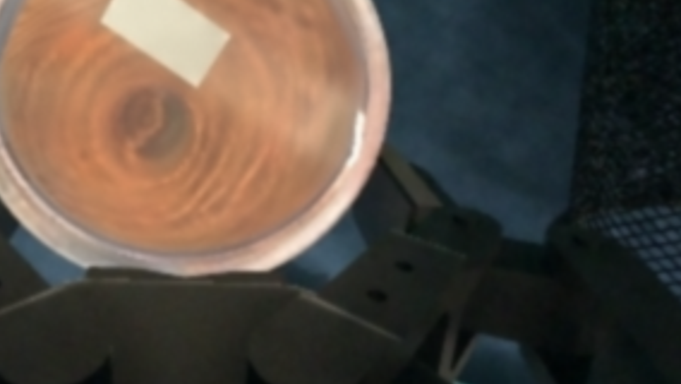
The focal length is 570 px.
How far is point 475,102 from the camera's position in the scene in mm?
195

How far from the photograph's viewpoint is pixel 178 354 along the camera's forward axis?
0.235 ft

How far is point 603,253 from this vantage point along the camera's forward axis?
11.1 cm

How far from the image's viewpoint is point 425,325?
0.263 feet

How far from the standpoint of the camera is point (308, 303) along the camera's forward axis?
7.1 cm

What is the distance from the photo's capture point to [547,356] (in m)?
0.116

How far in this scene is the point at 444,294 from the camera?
0.278ft
